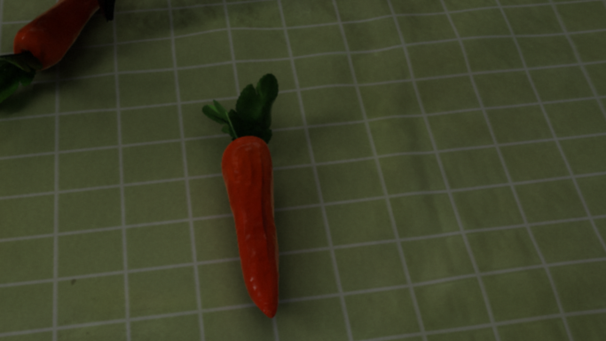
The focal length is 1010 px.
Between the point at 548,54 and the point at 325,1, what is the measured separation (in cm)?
19.7

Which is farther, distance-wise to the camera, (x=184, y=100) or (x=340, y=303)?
(x=184, y=100)

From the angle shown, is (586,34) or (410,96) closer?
(410,96)

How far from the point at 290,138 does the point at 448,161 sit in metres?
0.12

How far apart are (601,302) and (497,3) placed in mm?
314

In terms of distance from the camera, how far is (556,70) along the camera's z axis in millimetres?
831

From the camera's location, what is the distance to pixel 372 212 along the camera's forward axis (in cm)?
72.8

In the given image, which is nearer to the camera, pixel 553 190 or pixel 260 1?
pixel 553 190

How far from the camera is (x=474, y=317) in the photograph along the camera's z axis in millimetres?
668

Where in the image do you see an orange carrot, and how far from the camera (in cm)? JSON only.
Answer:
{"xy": [58, 22], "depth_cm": 80.9}

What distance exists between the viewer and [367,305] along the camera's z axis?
0.68 m

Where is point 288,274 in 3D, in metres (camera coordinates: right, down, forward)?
(-0.010, 0.071, 0.691)

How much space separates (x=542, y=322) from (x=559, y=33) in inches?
11.77

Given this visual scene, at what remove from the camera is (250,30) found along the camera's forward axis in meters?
0.85

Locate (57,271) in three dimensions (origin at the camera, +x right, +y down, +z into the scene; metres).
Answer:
(-0.168, 0.069, 0.691)

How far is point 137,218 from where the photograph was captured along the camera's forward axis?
0.72 metres

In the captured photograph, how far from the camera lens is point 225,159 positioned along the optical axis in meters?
0.72

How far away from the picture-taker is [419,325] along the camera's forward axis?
0.66 meters
